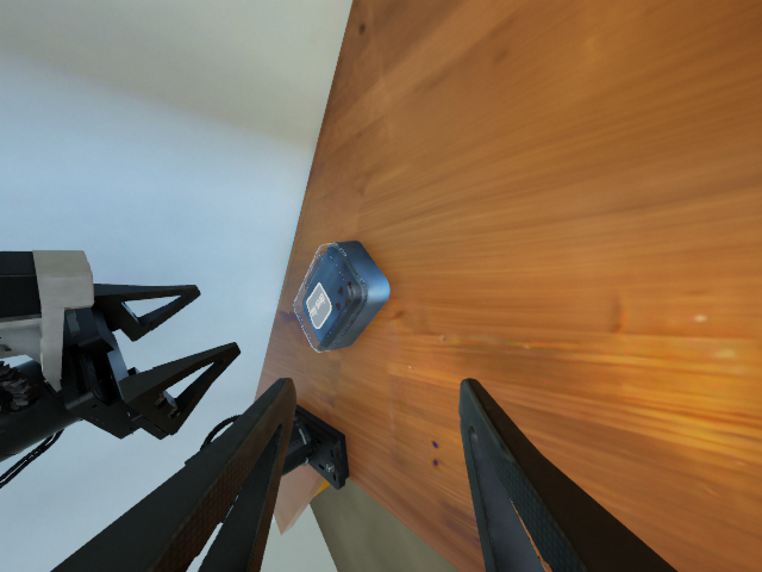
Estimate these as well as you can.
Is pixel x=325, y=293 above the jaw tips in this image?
yes
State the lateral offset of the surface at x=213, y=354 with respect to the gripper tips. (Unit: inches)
left by 6 in
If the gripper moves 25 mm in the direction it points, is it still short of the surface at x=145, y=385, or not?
yes
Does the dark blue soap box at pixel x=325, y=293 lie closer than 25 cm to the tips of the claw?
yes
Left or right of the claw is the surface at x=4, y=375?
left
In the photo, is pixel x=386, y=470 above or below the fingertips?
below
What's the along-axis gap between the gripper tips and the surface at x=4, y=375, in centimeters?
3 cm
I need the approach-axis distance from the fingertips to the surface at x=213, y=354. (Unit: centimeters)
9 cm
